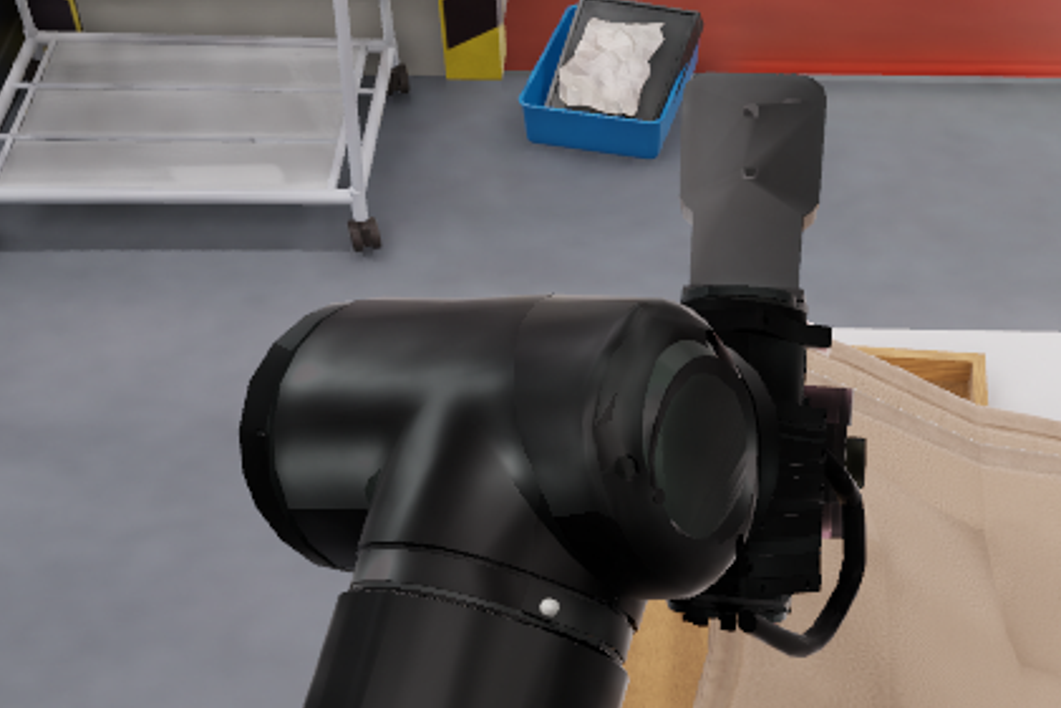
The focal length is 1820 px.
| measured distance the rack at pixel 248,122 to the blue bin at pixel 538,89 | 42 cm. |
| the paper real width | 12 cm. |
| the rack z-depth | 255 cm. |
